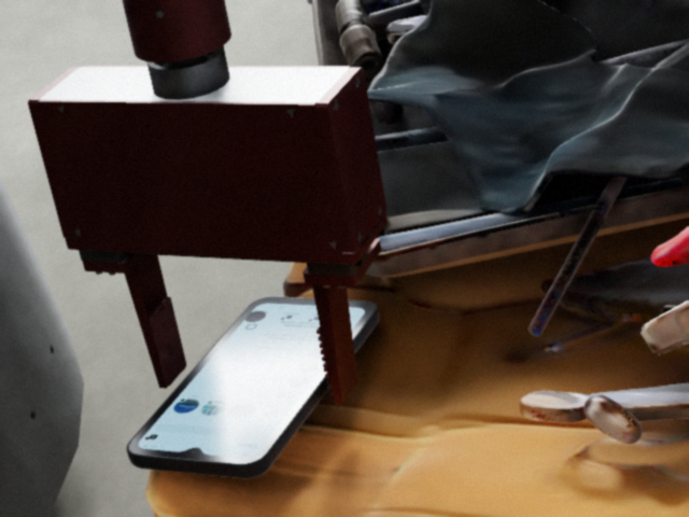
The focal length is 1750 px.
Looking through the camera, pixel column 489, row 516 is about 81 cm away.
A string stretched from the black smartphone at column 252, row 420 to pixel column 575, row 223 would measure 21 cm.
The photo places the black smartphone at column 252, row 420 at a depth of 87 cm.
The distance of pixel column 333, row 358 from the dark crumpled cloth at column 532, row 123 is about 21 cm.
